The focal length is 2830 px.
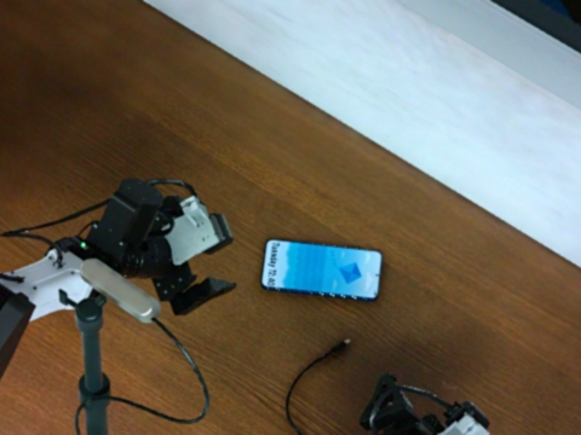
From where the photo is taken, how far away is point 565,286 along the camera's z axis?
3.763 meters

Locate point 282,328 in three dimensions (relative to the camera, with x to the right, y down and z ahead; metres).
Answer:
(-0.010, 0.145, 3.720)

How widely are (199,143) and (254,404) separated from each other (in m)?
0.397

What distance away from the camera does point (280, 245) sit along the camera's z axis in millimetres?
3769

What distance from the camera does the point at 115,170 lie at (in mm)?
3825

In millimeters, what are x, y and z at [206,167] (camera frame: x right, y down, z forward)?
(-114, -68, 3832)

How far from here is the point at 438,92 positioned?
3.654 metres

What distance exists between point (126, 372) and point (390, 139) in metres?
0.487

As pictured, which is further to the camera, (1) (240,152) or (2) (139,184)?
(1) (240,152)

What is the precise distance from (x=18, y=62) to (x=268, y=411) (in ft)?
2.058

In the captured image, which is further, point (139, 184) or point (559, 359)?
point (559, 359)

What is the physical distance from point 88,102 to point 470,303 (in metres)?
0.595

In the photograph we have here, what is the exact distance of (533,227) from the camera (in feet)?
12.385

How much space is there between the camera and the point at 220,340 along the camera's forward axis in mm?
3709

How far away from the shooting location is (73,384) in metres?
3.671

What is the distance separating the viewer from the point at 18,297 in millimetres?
3214

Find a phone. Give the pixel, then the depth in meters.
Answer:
(291, 272), 3.749 meters
